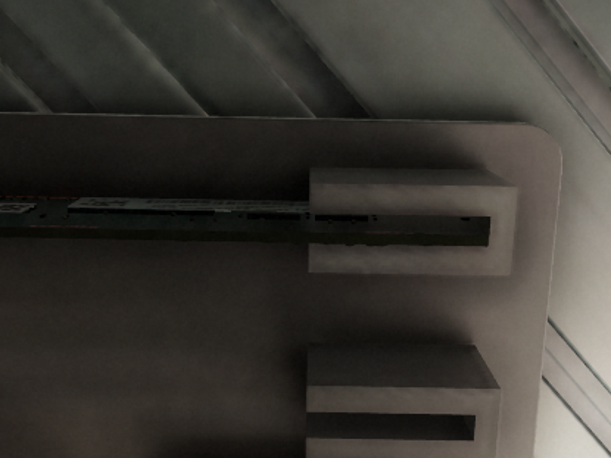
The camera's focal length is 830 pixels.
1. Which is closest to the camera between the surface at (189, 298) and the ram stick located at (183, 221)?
The ram stick located at (183, 221)
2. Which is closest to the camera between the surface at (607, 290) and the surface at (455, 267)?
The surface at (455, 267)
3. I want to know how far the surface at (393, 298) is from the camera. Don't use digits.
Seventeen centimetres
